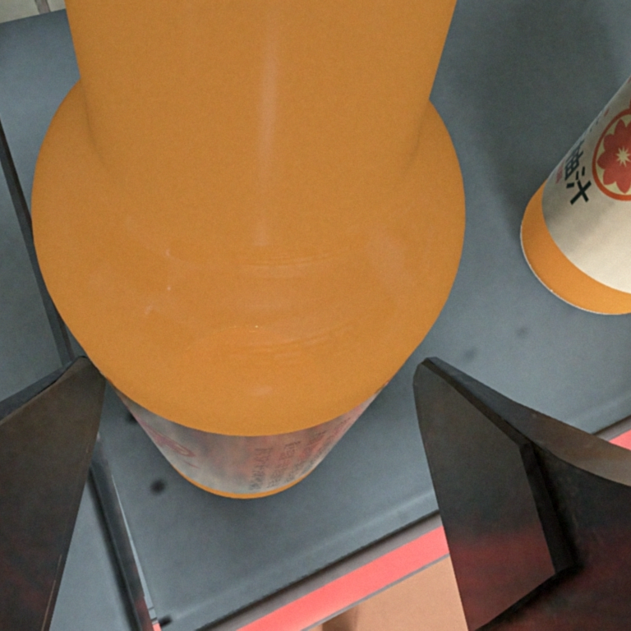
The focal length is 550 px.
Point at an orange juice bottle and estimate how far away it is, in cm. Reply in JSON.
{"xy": [223, 250], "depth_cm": 5.7}
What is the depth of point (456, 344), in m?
0.211
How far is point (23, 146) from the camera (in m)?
0.234
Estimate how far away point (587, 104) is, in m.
0.267
